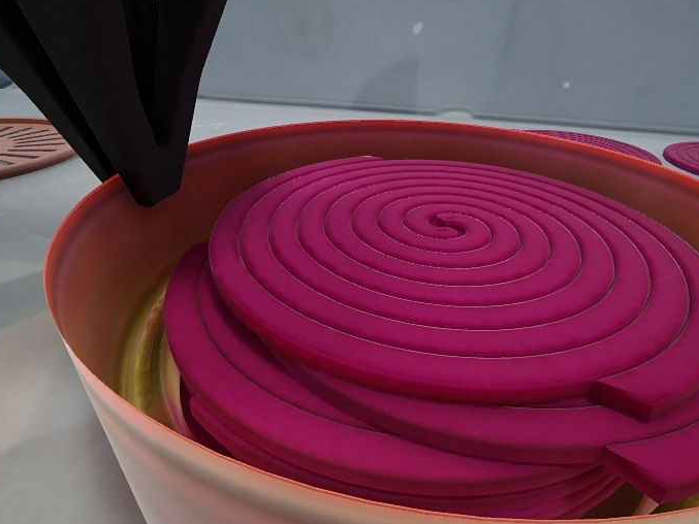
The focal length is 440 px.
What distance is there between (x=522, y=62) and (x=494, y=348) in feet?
1.27

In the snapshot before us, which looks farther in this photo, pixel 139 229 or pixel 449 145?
pixel 449 145

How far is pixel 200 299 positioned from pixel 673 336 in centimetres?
9.8

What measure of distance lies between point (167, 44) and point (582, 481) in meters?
0.13

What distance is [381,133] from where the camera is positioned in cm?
17.5

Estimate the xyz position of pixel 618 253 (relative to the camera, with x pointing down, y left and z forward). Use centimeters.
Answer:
(-0.2, -6.7, 10.5)

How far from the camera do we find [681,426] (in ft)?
0.22

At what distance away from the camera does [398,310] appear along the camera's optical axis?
0.08 m

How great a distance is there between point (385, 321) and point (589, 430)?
3.7 cm

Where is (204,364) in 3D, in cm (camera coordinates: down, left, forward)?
(2.0, 2.8, 8.5)

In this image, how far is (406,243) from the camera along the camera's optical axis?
109 millimetres

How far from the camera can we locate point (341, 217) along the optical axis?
12.1cm

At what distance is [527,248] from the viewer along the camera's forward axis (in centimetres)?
10.7

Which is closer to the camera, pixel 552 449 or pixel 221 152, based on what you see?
pixel 552 449

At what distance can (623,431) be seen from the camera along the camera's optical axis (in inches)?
2.59

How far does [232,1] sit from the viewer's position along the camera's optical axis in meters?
0.42

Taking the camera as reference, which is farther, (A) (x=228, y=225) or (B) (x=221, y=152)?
(B) (x=221, y=152)

